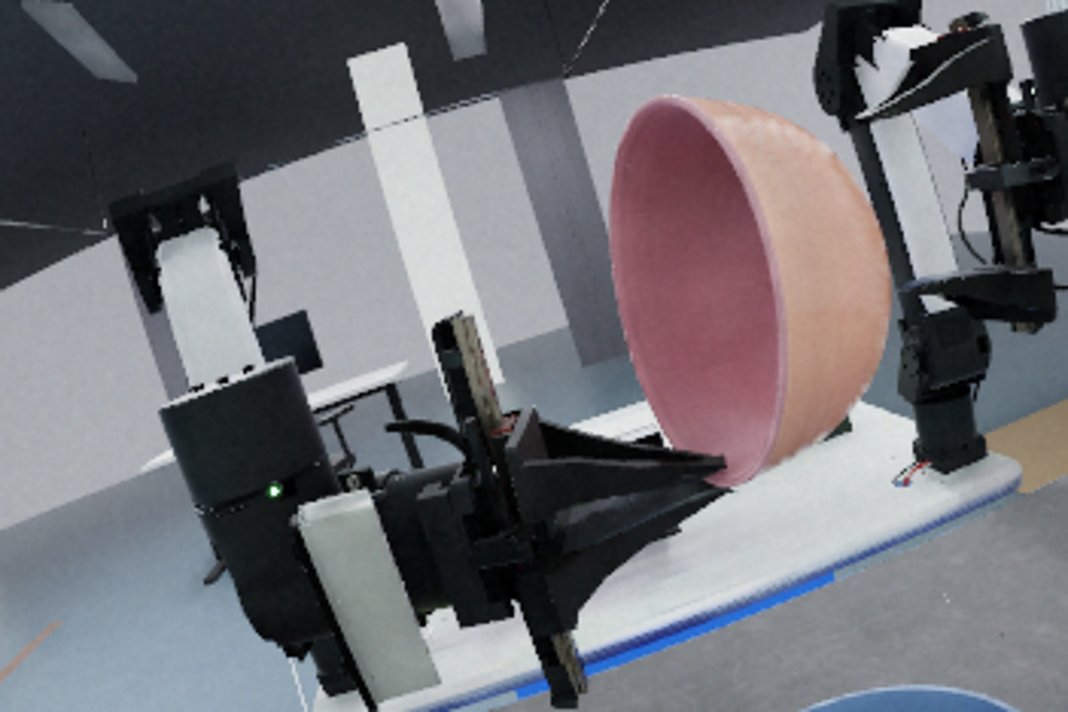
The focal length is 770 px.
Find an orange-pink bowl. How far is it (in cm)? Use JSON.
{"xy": [795, 235], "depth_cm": 21.8}
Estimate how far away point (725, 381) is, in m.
0.34
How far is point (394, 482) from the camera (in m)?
0.29
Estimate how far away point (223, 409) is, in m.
0.26
